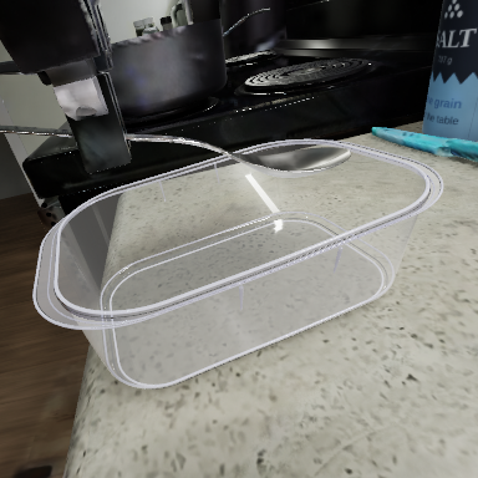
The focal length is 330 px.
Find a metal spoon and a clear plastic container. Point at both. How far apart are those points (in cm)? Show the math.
Metal spoon: pixel (270, 164), depth ≈ 18.7 cm
Clear plastic container: pixel (174, 252), depth ≈ 24.5 cm
Offset in the image plane ≈ 7.7 cm
Depth offset = 24.5 - 18.7 = 5.8 cm
Straight-line distance = sqrt(offset in the image plane^2 + depth offset^2) = sqrt(7.7^2 + 5.8^2) = 9.6 cm
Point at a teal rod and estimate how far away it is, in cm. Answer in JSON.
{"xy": [464, 149], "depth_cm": 27.9}
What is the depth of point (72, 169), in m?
0.37
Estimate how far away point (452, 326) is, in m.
0.15
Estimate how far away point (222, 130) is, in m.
0.37
